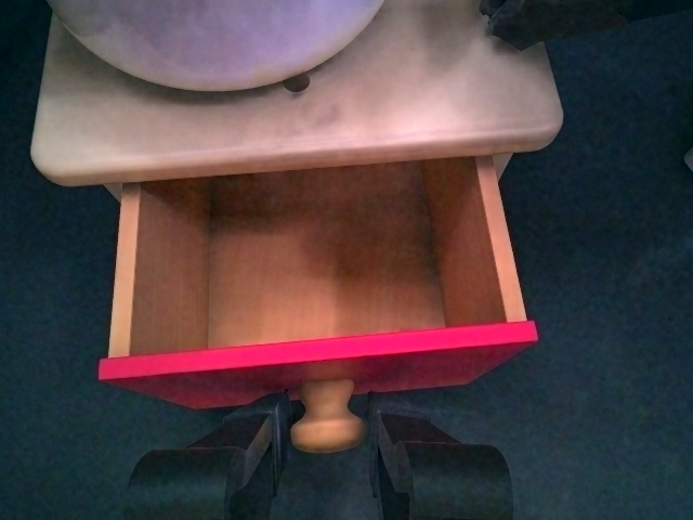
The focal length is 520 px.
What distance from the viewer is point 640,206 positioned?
10.25 inches

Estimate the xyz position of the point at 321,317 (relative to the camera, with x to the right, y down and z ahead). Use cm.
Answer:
(-1.1, 2.5, 22.4)

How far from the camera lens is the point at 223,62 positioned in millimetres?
129

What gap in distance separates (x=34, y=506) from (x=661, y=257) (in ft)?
0.978

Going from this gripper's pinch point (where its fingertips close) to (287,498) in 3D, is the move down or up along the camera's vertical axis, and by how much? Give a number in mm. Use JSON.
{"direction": "down", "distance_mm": 47}

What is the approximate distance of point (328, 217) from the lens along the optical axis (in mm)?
241

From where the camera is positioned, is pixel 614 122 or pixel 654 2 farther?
pixel 614 122

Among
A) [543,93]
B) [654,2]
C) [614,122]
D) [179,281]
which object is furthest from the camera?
[614,122]

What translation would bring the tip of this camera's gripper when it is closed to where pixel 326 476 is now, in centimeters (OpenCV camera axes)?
(-0.3, 3.9, 3.3)

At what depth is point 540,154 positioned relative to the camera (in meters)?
0.272

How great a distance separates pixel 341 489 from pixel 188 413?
7.3cm

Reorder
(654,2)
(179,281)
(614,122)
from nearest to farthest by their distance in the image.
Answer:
(654,2), (179,281), (614,122)

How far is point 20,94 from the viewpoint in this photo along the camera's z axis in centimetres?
28.8

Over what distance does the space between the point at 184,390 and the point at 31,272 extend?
13.8 centimetres

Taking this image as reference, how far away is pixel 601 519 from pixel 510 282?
0.431 feet

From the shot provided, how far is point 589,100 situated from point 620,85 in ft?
0.070

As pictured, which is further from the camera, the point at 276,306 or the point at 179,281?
the point at 276,306

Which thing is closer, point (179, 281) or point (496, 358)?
point (496, 358)

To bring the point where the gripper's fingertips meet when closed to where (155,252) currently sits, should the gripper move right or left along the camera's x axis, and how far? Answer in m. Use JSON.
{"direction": "left", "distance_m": 0.054}

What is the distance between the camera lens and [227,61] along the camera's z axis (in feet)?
0.424

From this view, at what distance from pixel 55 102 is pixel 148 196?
3.6 cm

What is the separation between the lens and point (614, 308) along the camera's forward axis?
242 millimetres

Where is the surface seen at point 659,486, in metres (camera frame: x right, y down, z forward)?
(0.128, 0.093, 0.214)

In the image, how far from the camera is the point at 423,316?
8.81 inches

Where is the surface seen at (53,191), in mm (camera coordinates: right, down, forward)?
(-149, -35, 266)

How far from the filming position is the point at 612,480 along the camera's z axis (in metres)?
0.215

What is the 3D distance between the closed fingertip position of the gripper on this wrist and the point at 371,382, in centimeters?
1.7
